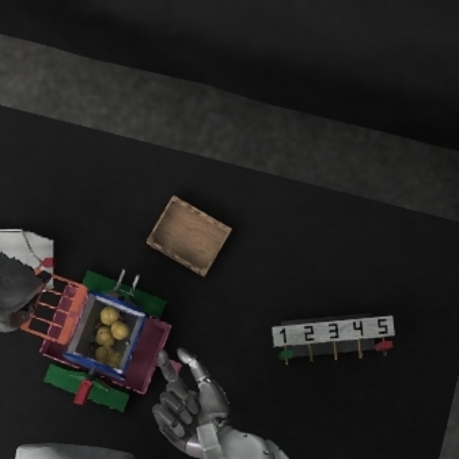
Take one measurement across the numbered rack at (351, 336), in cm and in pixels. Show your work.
True span ≈ 19.8 cm
Edge pixels: (273, 344), (394, 332)
Span in the image = √((394 - 273)² + (344 - 332)²) = 122 px
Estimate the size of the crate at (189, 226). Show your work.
True span ≈ 11.3 cm
Edge pixels: (158, 218), (218, 253)
Span in the image = √((218 - 158)² + (253 - 218)²) = 69 px
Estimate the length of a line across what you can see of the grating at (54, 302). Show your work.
True span ≈ 9.8 cm
Edge pixels: (43, 336), (64, 278)
Span in the image = √((64 - 43)² + (336 - 278)²) = 62 px
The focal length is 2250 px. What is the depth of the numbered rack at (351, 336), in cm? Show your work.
Depth = focal length × true span / span in the image = 2250 × 19.8 / 122 = 365.2 cm
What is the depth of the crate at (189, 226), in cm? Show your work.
Depth = focal length × true span / span in the image = 2250 × 11.3 / 69 = 368.5 cm
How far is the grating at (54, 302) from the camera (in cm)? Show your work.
Depth = focal length × true span / span in the image = 2250 × 9.8 / 62 = 355.6 cm
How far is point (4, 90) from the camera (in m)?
4.540
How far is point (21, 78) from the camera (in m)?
4.544
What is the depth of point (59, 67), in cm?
454.8
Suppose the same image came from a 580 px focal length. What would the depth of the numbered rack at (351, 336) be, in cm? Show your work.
Depth = focal length × true span / span in the image = 580 × 19.8 / 122 = 94.1 cm
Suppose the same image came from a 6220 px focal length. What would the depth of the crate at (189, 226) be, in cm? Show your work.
Depth = focal length × true span / span in the image = 6220 × 11.3 / 69 = 1018.6 cm
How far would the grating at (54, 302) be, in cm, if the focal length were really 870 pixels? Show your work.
Depth = focal length × true span / span in the image = 870 × 9.8 / 62 = 137.5 cm
